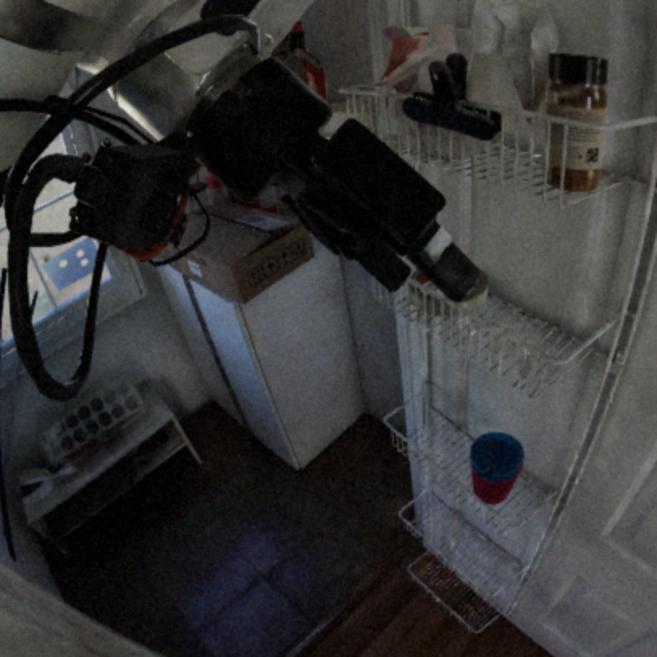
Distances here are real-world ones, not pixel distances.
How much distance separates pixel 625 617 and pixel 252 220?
1.332 meters

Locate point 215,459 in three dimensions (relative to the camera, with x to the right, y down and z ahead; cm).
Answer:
(-47.1, 52.7, 172.6)

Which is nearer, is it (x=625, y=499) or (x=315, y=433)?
(x=625, y=499)

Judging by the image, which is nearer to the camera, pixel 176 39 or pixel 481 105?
pixel 176 39

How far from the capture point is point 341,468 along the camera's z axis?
5.277 feet

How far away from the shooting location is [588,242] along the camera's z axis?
0.377 m

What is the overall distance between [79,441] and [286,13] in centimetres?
166.5

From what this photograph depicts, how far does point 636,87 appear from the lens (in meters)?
0.263

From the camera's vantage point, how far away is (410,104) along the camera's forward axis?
1.027 ft

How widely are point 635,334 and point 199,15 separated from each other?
1.471 feet

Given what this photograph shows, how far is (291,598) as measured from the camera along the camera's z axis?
1.232 metres

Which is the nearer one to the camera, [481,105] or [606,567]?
[481,105]

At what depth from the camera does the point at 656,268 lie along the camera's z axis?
31.8 centimetres

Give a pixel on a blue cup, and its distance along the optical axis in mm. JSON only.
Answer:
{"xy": [504, 459], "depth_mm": 612}

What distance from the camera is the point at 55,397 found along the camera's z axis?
0.110m

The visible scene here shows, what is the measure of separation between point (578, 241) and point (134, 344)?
1612mm

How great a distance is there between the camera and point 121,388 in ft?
5.206

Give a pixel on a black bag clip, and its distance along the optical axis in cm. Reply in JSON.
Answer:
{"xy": [481, 128], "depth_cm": 28.2}

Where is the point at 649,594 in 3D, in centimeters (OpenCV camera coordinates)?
(48.8, 43.8, 48.1)
